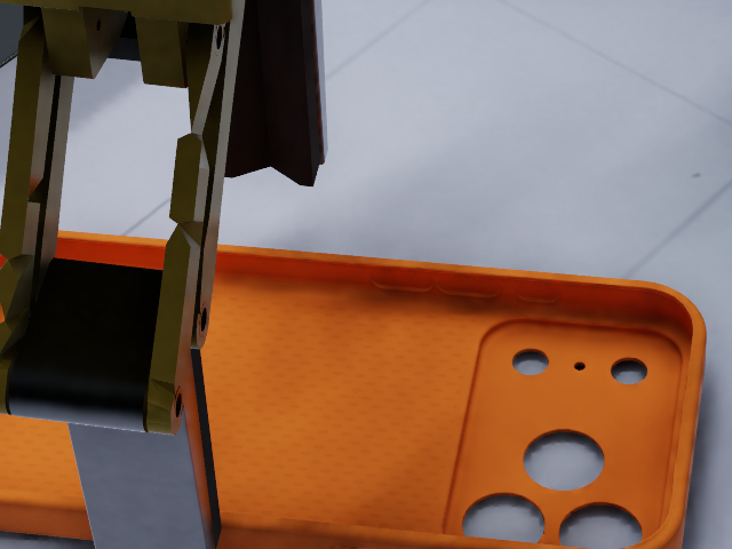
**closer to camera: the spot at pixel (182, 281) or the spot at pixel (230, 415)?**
spot at pixel (182, 281)

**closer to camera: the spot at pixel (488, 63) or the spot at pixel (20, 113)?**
spot at pixel (20, 113)

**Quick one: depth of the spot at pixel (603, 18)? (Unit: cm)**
66.4

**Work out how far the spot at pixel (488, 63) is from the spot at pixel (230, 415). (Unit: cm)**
12.4

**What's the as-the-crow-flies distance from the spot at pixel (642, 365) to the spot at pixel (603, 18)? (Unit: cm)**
11.0

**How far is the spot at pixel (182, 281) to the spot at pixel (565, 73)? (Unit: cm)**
22.0

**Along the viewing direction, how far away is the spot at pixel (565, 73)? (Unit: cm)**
65.1

